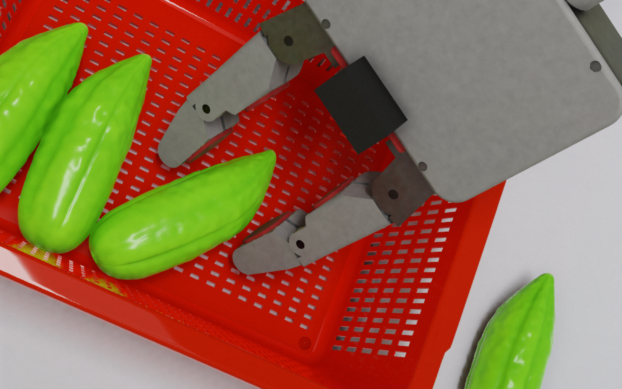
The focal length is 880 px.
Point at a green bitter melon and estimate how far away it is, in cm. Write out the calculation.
Pixel: (184, 209)
Edges: (92, 257), (269, 184)
Size in pixels = √((269 − 92)² + (257 − 184)²) = 191 px
Real size ≈ 12.0 cm
Distance from the camera = focal length × real size ÷ size in pixels = 880 × 12.0 ÷ 191 = 55.3 cm
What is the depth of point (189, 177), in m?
0.56
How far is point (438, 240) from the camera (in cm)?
65.3
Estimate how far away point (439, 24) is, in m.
0.43
